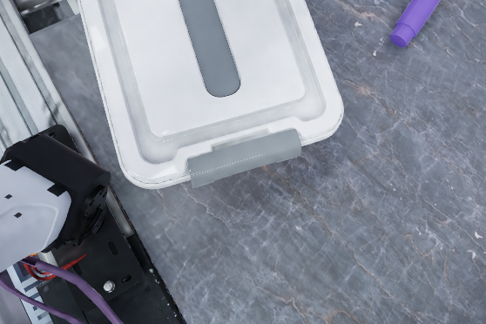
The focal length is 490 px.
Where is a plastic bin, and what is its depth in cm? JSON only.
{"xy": [223, 157], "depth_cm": 43.9}
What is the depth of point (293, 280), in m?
0.567
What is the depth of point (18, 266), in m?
0.542
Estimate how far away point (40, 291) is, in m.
0.521
